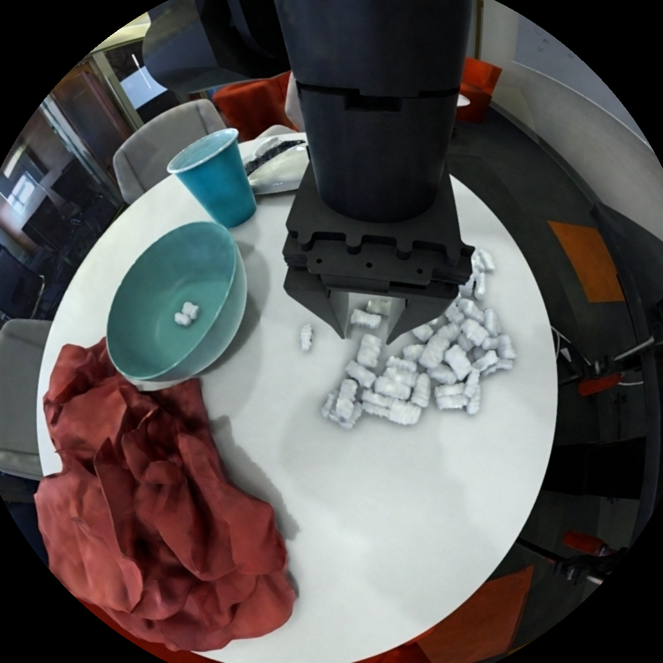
### In three-dimensional space, how far apart are the spot at x=442, y=374 and the teal bowl near x=147, y=332?
Options: 12 centimeters | 7 centimeters | 19 centimeters | 31 centimeters
31 centimeters

### distance camera the spot at x=509, y=428
Options: 36 centimeters | 17 centimeters
17 centimeters

### Please verify whether the lens is less than 6 centimeters from the red towel near x=145, y=539.
Options: Yes | No
No

### What's the depth of the teal bowl near x=147, y=332 in this frame?
Options: 44 centimeters | 81 centimeters | 24 centimeters | 147 centimeters
24 centimeters

### Between the blue plastic cup near x=195, y=166 and the red towel near x=145, y=539, how far is it?
Options: 34 centimeters | 23 centimeters | 71 centimeters | 49 centimeters
34 centimeters

